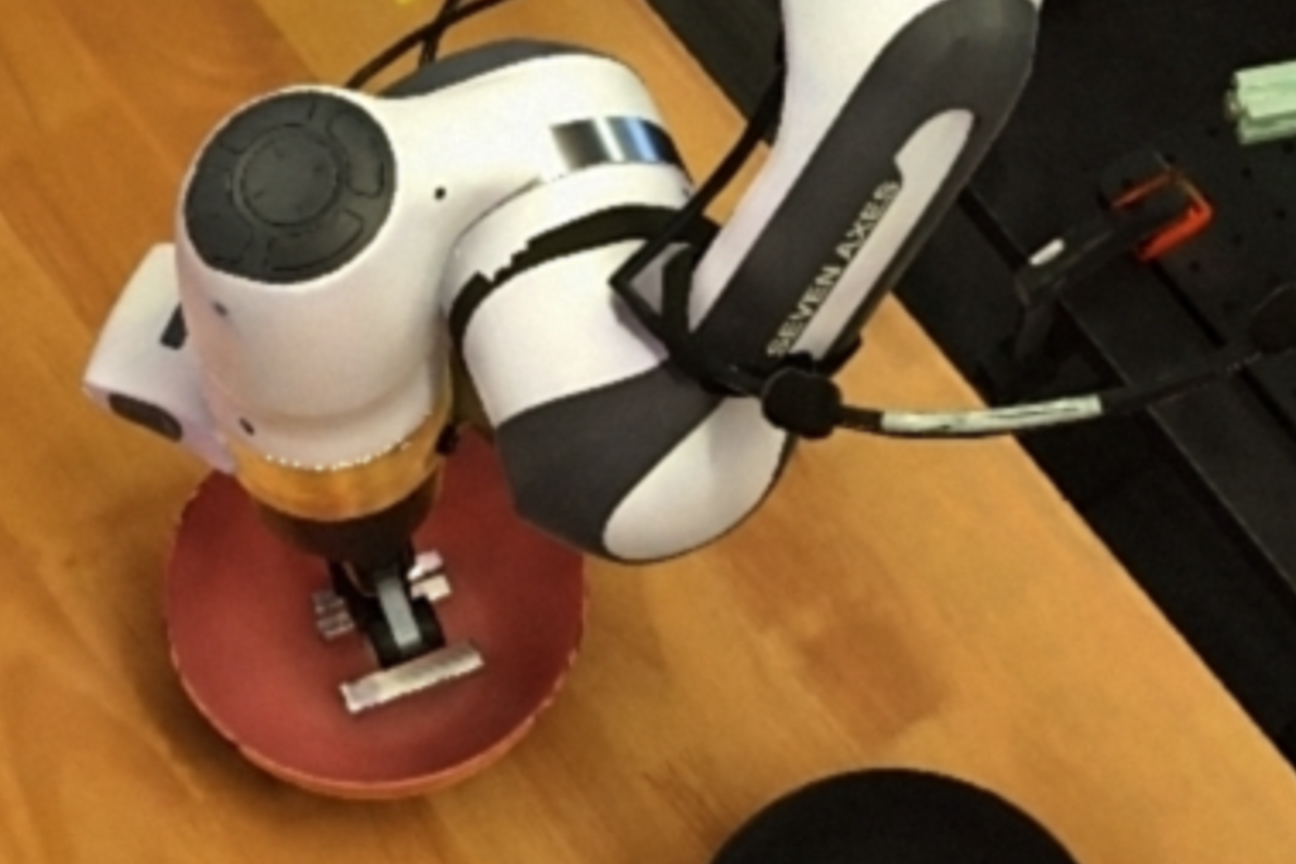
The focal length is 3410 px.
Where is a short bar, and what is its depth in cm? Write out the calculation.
Pixel: (420, 677)
Opposite edges: (346, 704), (479, 656)
Span in the image = √((479 − 346)² + (704 − 656)²) = 141 px
Actual span ≈ 5.8 cm
Depth = focal length × actual span / span in the image = 3410 × 5.8 / 141 = 140.3 cm
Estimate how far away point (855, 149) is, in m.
1.017
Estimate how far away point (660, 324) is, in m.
1.072
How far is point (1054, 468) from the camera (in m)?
2.178
